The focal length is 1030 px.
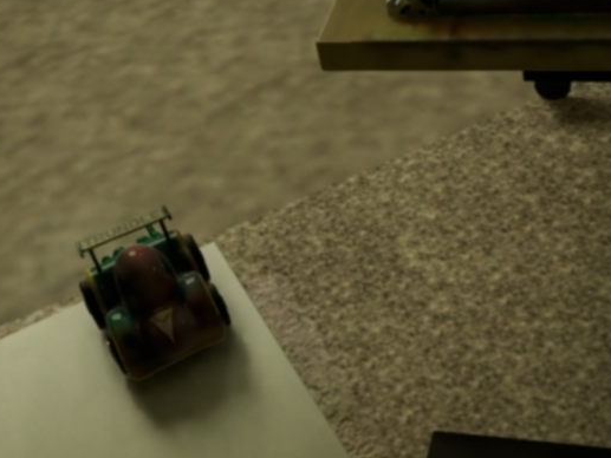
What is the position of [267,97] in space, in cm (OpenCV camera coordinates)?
(-7.4, -26.0, 202.6)

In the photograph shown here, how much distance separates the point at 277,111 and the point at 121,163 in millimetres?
312

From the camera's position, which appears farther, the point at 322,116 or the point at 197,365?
the point at 322,116

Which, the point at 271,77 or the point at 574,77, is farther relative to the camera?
the point at 271,77

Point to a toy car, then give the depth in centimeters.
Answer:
(150,277), 51.5 centimeters

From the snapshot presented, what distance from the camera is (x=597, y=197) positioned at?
162.6 centimetres

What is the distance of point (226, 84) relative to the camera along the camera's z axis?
6.853 feet

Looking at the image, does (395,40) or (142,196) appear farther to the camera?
(142,196)

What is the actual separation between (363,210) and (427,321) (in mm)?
279

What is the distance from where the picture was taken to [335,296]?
1582 mm

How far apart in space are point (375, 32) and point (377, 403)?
765mm

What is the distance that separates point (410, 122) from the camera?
6.158ft

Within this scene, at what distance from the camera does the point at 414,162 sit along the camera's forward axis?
5.844ft

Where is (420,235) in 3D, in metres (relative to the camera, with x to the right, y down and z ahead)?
(0.185, 0.010, 1.644)

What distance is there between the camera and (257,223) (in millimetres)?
1744

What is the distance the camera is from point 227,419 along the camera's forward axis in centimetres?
49.9

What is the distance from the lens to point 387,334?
1.504 m

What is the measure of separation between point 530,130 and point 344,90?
0.394 metres
